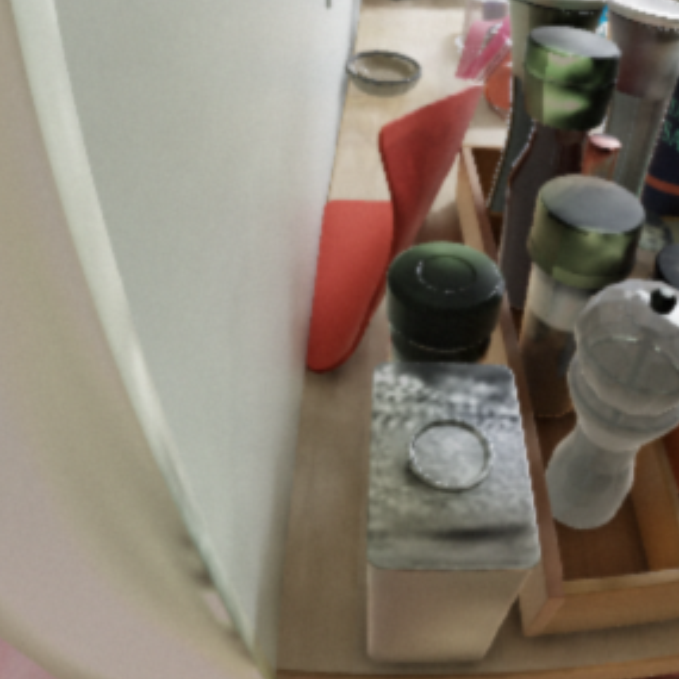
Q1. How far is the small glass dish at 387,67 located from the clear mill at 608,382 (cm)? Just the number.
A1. 58.5

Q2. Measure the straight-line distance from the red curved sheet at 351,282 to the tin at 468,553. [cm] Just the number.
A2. 27.4

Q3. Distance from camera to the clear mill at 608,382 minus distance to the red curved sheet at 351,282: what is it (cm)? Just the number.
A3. -22.1

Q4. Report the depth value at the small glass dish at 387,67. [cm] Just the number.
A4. 69.8

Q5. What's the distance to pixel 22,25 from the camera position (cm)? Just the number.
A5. 6.0

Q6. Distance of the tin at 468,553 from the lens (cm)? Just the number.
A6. 18.7

